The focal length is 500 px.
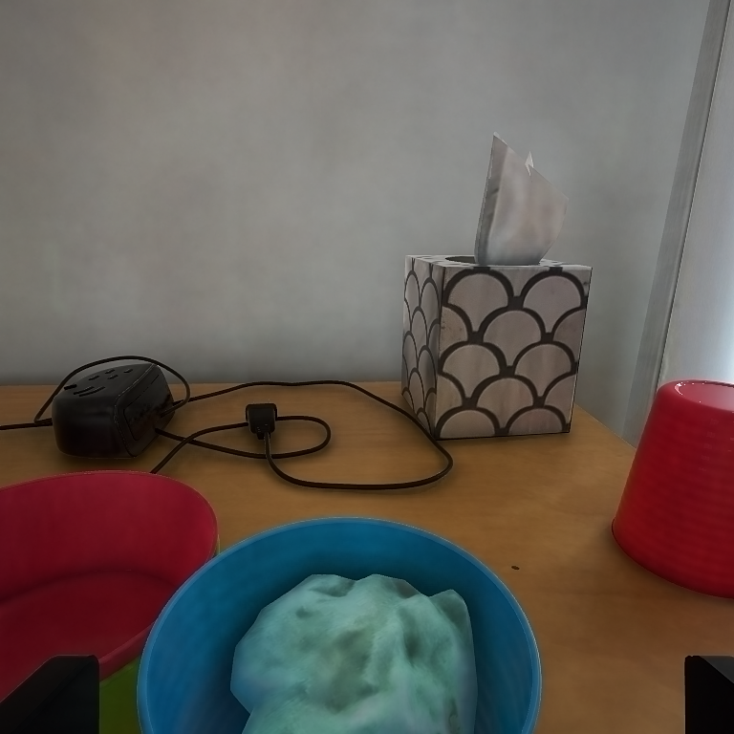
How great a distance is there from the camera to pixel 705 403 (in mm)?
224

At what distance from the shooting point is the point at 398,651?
0.347 ft

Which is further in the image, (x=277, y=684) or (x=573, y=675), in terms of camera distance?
(x=573, y=675)

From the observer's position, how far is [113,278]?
51.2 centimetres

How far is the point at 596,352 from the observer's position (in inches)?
22.27

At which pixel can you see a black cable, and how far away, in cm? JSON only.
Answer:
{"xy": [263, 426], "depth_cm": 36.8}

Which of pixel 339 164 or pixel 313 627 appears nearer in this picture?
pixel 313 627

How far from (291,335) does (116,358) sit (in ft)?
0.563

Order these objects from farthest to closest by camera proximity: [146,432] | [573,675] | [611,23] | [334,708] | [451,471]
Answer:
1. [611,23]
2. [146,432]
3. [451,471]
4. [573,675]
5. [334,708]

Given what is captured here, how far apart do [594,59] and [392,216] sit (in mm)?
240

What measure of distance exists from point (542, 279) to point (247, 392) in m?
0.283

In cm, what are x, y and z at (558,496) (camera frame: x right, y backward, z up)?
(11.7, -30.6, -7.9)

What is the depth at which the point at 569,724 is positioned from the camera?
0.548 feet

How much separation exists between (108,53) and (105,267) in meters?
0.194

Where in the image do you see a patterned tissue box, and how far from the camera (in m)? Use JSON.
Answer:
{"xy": [472, 317], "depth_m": 0.356}

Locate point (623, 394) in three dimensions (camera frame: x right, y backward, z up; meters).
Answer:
(0.300, -0.583, -0.032)

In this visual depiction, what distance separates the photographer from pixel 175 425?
1.310 ft

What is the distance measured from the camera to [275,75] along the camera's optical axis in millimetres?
467

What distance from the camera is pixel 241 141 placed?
482mm
